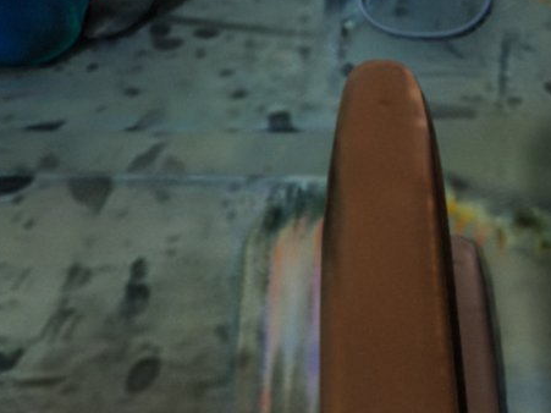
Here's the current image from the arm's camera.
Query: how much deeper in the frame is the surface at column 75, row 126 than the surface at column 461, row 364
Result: 5.4 inches.
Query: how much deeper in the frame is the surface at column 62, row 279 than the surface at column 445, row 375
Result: 4.2 inches.
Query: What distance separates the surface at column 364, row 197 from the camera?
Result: 4.8 inches.
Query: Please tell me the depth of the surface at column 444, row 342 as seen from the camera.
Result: 4.1 inches.
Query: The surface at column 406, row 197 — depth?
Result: 4.8 inches.
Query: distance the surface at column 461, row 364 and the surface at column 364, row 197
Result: 1.3 inches.
